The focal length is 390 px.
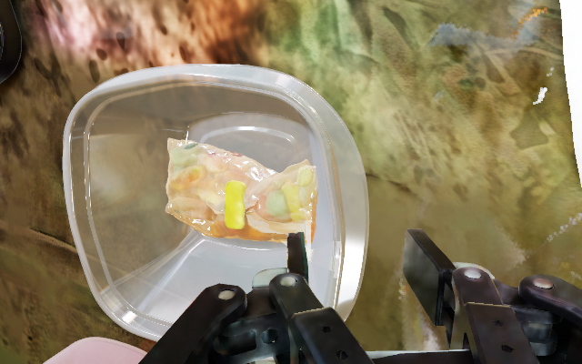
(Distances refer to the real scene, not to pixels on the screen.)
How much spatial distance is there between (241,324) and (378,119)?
181 millimetres

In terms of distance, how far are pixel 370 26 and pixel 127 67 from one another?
0.176 meters

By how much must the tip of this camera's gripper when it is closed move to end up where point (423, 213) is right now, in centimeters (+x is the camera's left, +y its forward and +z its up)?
(-6.4, 9.7, 0.8)

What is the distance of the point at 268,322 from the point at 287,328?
14 millimetres

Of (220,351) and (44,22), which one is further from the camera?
(44,22)

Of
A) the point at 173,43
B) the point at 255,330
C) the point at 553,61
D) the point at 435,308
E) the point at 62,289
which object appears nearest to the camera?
the point at 255,330

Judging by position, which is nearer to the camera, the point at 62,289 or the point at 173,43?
the point at 173,43

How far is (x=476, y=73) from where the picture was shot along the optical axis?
9.27 inches

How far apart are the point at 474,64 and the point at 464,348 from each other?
0.187m

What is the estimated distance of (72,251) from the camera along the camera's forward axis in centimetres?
34.9

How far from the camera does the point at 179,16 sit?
0.268 metres

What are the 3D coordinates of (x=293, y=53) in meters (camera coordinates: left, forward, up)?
(-0.001, 0.257, 0.085)

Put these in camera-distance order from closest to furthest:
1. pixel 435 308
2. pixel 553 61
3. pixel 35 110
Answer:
pixel 435 308, pixel 553 61, pixel 35 110

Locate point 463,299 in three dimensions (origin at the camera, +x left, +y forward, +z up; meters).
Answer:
(-0.048, 0.109, -0.033)

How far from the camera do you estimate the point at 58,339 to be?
38.4 centimetres

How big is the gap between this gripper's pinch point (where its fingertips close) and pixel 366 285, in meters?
0.134

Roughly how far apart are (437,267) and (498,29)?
0.167 metres

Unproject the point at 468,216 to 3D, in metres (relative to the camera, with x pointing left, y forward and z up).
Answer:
(-0.118, 0.260, -0.023)

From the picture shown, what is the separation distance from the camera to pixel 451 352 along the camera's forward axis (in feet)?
0.306

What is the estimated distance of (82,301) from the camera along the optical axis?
0.362 meters

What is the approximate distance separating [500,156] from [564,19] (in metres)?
0.081

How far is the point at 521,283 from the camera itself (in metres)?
0.118

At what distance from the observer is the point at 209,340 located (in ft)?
0.323

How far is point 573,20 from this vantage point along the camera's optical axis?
213 mm

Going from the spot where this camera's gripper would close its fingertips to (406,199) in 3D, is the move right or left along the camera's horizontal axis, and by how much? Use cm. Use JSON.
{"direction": "right", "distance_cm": 5.2}

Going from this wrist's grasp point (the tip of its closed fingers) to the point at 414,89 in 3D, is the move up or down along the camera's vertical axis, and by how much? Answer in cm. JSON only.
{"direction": "up", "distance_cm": 8.7}

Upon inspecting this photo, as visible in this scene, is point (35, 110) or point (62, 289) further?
point (62, 289)
